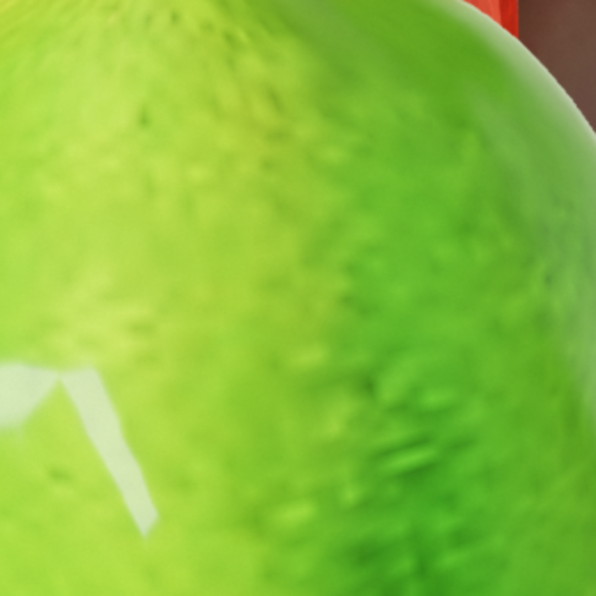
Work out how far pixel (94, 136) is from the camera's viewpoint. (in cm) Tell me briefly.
Looks like 3.7 cm.
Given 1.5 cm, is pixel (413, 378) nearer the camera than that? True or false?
false
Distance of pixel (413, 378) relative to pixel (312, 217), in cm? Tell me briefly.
Close to 0.7 cm.
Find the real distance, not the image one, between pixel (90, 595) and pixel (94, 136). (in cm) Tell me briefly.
Just about 1.8 cm.
